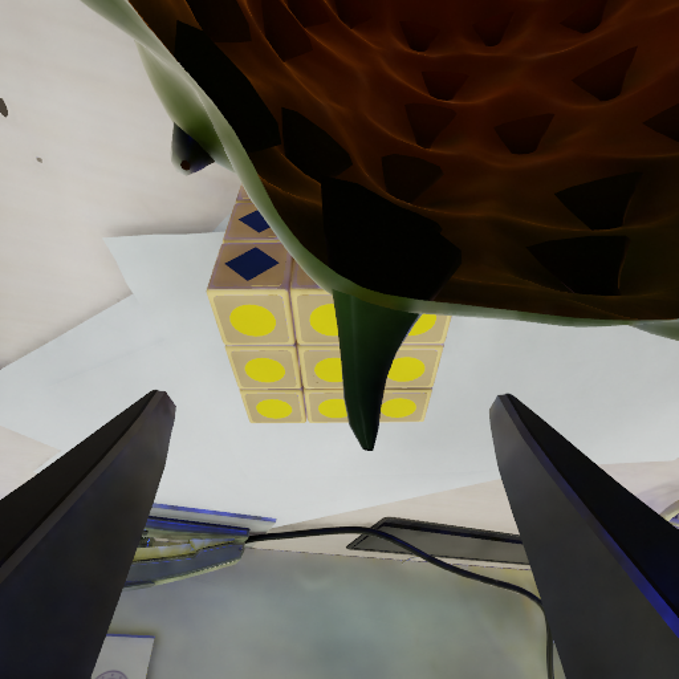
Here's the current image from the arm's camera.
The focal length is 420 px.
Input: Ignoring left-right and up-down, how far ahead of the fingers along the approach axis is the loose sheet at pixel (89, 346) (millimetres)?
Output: 67 millimetres.
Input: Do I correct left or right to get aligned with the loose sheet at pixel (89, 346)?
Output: Left.
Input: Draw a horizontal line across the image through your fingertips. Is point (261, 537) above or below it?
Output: Below.
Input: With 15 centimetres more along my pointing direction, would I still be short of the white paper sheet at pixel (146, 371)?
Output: Nope.
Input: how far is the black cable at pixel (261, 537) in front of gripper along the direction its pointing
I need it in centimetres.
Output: 8.4 centimetres.
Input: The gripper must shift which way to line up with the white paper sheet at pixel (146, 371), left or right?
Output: Left.
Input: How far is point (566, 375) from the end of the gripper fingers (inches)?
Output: 6.0 inches.
